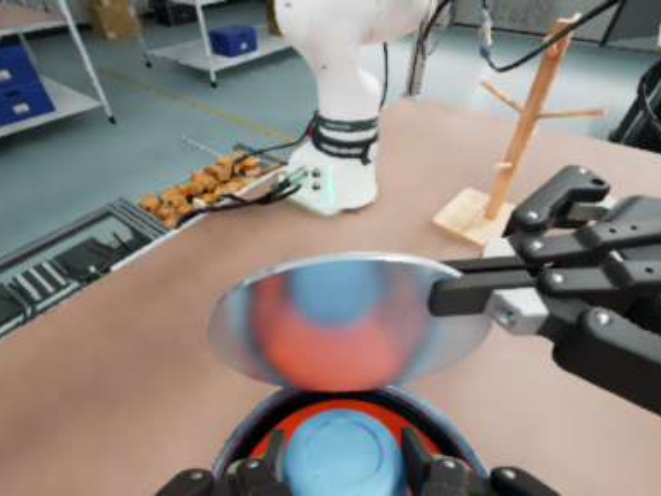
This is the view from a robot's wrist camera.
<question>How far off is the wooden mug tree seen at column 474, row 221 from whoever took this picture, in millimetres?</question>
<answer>approximately 674 millimetres</answer>
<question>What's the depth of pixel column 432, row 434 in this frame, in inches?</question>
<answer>approximately 8.8 inches</answer>
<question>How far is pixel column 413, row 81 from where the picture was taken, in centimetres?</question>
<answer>approximately 115.7 centimetres</answer>
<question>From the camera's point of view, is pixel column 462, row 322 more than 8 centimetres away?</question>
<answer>yes</answer>
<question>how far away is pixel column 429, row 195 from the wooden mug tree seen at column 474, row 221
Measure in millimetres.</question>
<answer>approximately 128 millimetres</answer>
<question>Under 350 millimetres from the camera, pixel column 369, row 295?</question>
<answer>yes</answer>
